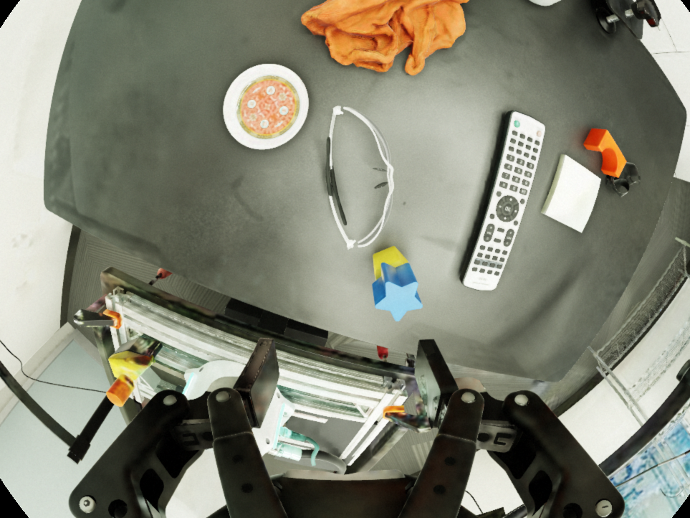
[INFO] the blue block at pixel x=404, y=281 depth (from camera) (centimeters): 24.7
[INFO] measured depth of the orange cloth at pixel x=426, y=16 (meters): 0.199
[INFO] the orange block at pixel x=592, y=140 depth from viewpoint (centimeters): 23.4
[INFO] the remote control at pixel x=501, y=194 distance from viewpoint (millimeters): 262
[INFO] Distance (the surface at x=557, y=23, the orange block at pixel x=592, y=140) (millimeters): 153
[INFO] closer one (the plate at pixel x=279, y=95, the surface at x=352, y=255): plate at pixel x=279, y=95
